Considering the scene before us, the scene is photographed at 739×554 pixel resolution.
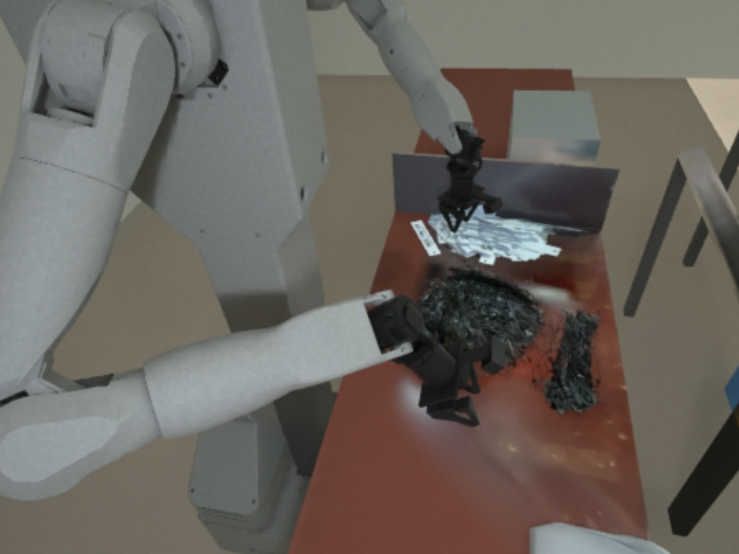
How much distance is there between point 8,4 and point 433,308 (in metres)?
0.944

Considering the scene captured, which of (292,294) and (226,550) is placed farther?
(226,550)

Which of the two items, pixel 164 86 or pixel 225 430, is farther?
pixel 225 430

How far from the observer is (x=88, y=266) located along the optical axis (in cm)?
55.6

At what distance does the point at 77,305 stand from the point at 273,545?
1.165 m

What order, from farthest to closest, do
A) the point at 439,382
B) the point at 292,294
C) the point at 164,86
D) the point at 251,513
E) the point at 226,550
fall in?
the point at 226,550
the point at 251,513
the point at 292,294
the point at 439,382
the point at 164,86

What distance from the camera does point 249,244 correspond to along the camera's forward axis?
0.911m

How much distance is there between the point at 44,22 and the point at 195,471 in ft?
3.939

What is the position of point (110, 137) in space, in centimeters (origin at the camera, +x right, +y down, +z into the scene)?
(-27.0, -14.5, 54.8)

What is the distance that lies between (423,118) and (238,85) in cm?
54.9

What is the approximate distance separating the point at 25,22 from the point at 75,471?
602 mm

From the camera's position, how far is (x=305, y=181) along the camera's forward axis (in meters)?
0.856

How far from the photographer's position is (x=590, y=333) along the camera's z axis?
117.7 centimetres

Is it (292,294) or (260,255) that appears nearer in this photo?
(260,255)

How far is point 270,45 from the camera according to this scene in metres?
0.684

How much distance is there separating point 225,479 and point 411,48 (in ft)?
3.918

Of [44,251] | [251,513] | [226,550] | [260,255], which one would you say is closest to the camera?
[44,251]

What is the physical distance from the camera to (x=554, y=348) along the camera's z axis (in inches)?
45.50

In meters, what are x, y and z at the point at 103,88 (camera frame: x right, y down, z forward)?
(-0.271, -0.192, 0.536)

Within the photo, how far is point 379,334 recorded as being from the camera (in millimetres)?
701

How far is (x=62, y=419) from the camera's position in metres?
0.529

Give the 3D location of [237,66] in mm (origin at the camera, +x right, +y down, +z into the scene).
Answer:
(-176, -280, 697)

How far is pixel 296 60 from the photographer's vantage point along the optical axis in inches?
30.49
